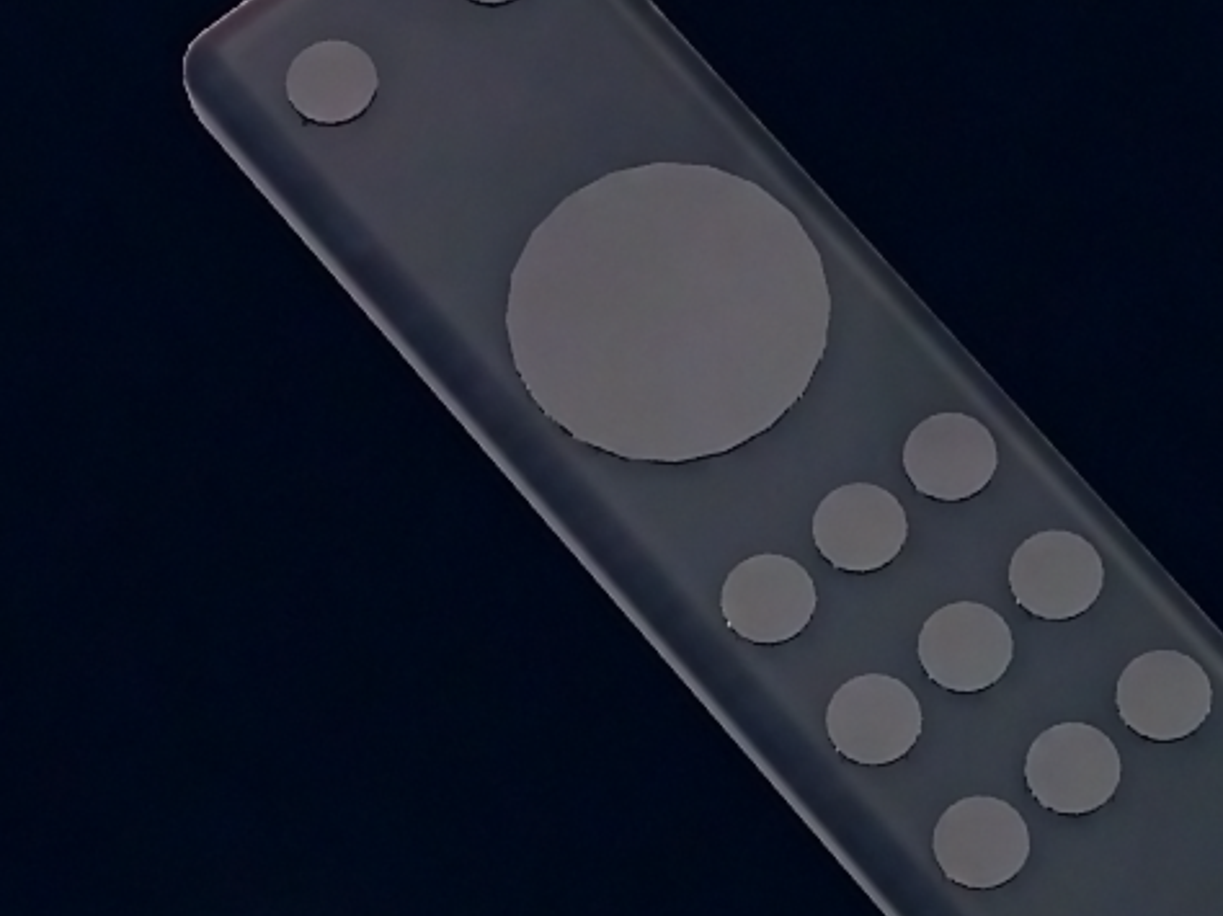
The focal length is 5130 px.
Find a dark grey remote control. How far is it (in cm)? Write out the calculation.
Position in the image: (1074, 891)
Edge pixels: (667, 663), (993, 382)
Size in the image = √((993 - 667)² + (663 - 382)²) = 430 px
True size ≈ 3.7 cm
Depth = focal length · true size / size in the image = 5130 · 3.7 / 430 = 44.1 cm
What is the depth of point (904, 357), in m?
0.44
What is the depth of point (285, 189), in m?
0.45
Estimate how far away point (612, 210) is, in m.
0.45
